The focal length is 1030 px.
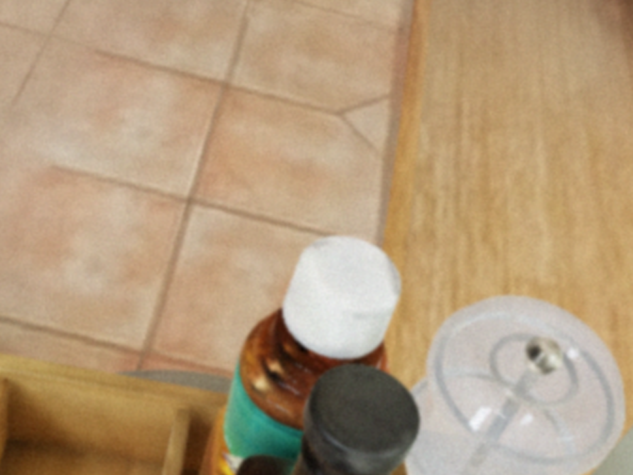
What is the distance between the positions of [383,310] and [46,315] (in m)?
1.402

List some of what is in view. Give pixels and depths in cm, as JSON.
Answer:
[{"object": "clear container", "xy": [503, 415], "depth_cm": 27.0}]

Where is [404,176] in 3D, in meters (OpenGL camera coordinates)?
(0.171, 0.119, -2.037)

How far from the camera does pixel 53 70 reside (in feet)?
6.640

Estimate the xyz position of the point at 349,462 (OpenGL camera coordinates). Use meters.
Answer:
(0.007, -0.050, -0.228)

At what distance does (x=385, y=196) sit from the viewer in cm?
198.5

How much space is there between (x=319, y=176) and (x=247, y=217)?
0.651 feet

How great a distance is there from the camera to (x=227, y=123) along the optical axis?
2032mm

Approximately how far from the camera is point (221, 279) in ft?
5.688

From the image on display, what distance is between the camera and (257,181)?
6.333 ft

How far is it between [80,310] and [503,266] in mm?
785

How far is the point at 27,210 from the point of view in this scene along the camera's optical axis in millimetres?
1744

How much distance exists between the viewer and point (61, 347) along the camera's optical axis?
1557 millimetres

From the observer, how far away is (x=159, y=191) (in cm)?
185.1

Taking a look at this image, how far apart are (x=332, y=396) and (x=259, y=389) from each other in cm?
5.5
